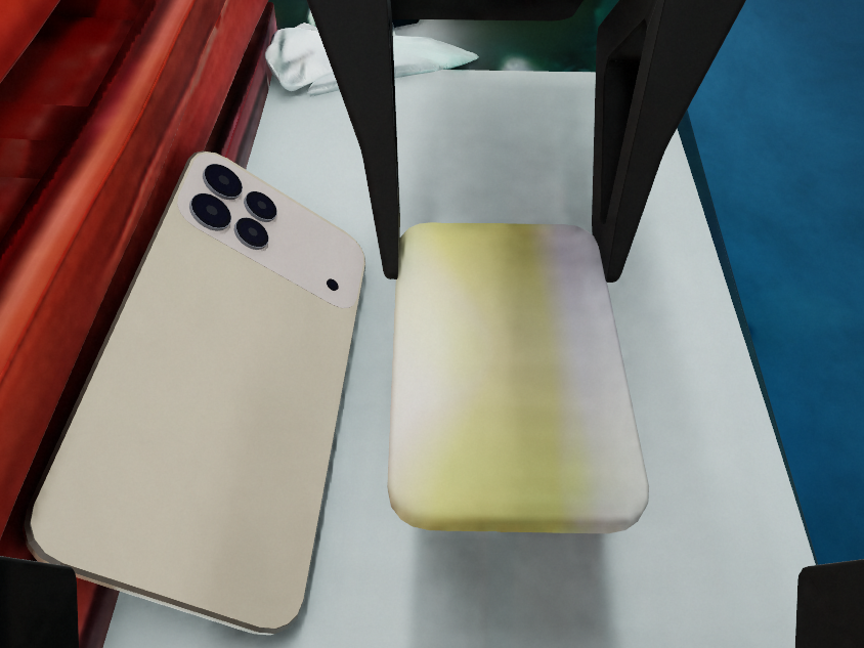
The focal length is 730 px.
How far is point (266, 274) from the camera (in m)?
0.263
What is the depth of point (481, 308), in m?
0.180
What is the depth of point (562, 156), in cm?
35.6
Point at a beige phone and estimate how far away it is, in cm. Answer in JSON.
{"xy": [238, 305], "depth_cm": 24.8}
